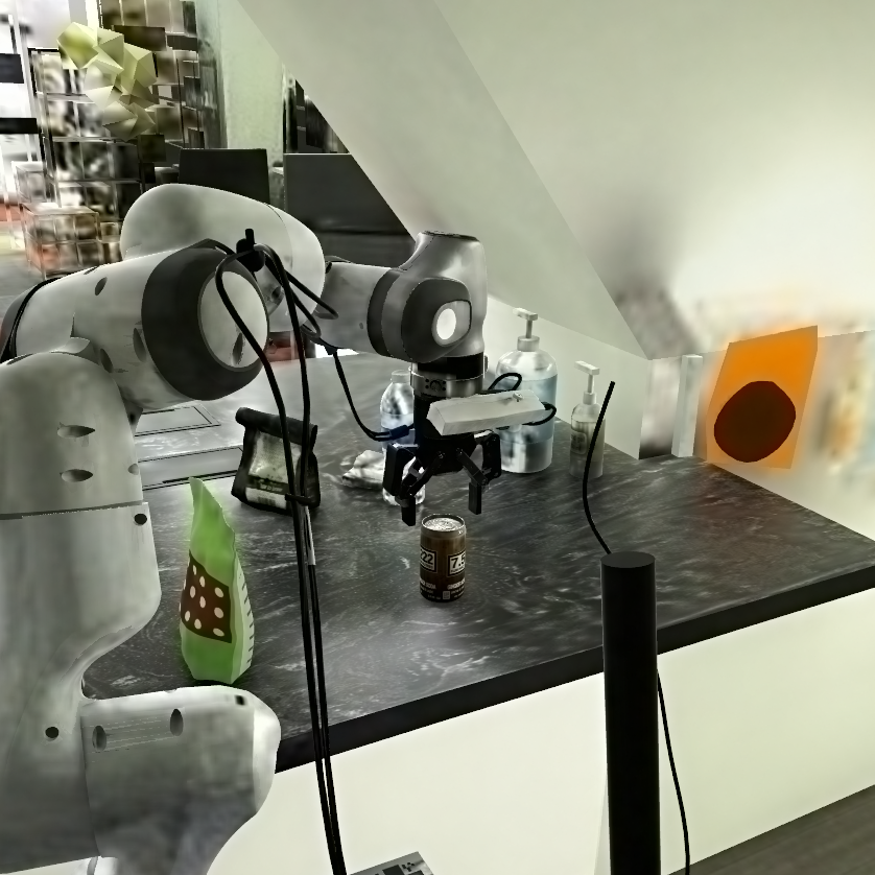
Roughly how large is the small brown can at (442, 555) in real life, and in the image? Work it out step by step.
True size ≈ 11.5 cm
Opposite edges: (442, 513), (442, 603)
Size in the image = 603 - 513 = 90 px
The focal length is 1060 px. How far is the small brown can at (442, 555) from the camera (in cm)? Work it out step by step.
Distance from the camera = focal length * true size / size in the image = 1060 * 11.5 / 90 = 135.4 cm
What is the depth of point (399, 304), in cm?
108.9
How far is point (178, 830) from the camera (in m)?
0.731
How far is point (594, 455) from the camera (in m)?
1.747
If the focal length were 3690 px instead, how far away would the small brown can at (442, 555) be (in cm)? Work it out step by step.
Distance from the camera = focal length * true size / size in the image = 3690 * 11.5 / 90 = 471.5 cm
